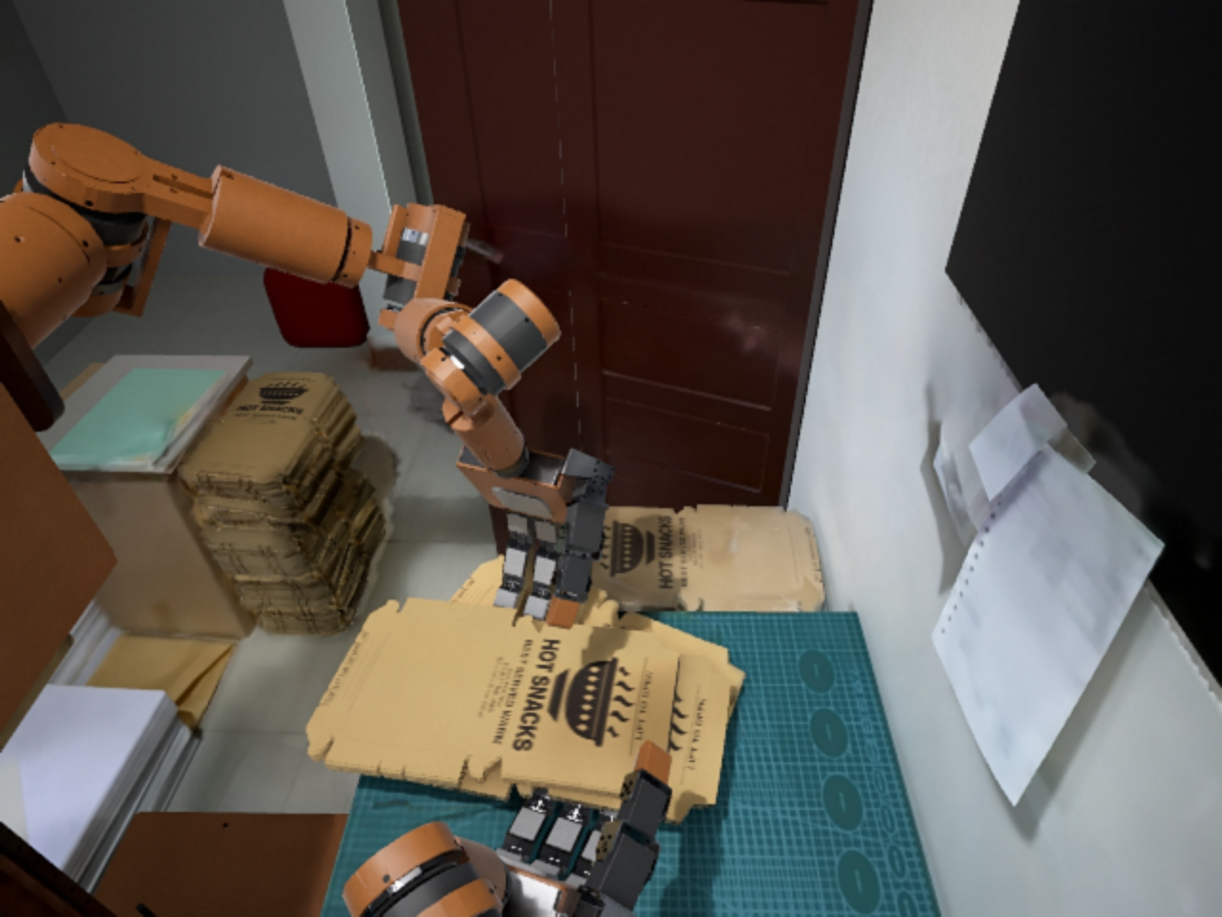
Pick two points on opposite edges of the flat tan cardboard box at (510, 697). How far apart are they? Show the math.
True span ≈ 38.5 cm
Edges: (334, 675), (669, 717)
Span in the image = √((669 - 334)² + (717 - 675)²) = 338 px
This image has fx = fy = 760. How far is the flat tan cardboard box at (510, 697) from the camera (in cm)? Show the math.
Distance = focal length × true span / span in the image = 760 × 38.5 / 338 = 86.6 cm
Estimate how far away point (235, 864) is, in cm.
123.2
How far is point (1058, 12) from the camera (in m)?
0.50
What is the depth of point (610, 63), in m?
1.16
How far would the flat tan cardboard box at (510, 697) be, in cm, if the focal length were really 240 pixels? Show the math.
Distance = focal length × true span / span in the image = 240 × 38.5 / 338 = 27.3 cm
